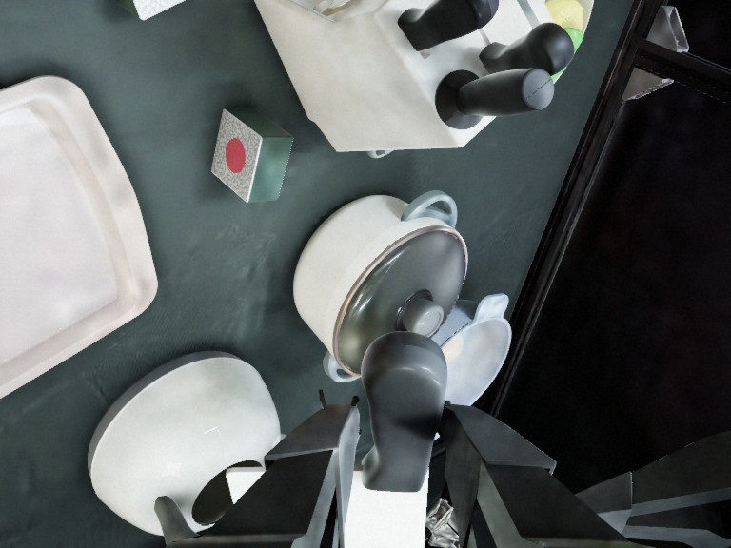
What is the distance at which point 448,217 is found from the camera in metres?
0.493

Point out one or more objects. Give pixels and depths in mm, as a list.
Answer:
- dark grey pot lid (410, 290): 471 mm
- toy kitchen knife (542, 44): 255 mm
- small green block (252, 139): 373 mm
- white round pot (323, 301): 463 mm
- toy sharpening steel (492, 96): 267 mm

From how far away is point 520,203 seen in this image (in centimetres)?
65.1

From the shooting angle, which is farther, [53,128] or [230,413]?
[230,413]

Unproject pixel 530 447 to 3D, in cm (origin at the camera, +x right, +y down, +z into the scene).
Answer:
(3.1, 3.3, 14.0)

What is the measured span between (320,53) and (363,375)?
0.763 feet

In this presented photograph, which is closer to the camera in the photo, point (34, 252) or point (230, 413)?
point (34, 252)

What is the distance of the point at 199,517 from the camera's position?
50.7 cm

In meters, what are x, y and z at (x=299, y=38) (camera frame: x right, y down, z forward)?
(-0.032, -0.112, 0.353)

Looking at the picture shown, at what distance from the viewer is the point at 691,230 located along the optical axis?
0.628 meters

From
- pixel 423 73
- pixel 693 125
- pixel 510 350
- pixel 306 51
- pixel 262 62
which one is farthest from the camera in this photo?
pixel 510 350

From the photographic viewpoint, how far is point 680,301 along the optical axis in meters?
0.650

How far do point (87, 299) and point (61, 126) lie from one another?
10.5 cm

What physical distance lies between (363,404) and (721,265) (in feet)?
1.071

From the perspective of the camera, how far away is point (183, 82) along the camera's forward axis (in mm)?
365

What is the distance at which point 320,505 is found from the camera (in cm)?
12.6

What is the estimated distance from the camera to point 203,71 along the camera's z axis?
0.369m

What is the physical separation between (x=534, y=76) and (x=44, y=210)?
0.769 feet
